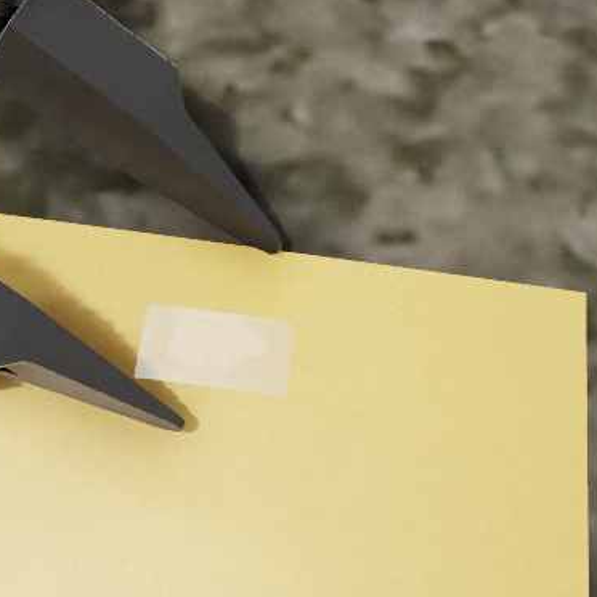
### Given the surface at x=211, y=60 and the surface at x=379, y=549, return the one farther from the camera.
the surface at x=211, y=60

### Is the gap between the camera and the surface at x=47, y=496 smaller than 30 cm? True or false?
true

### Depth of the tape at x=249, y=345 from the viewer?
around 17.8 cm

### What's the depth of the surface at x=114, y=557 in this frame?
around 16.5 cm

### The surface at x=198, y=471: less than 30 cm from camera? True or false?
true

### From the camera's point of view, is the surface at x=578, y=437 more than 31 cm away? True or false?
false

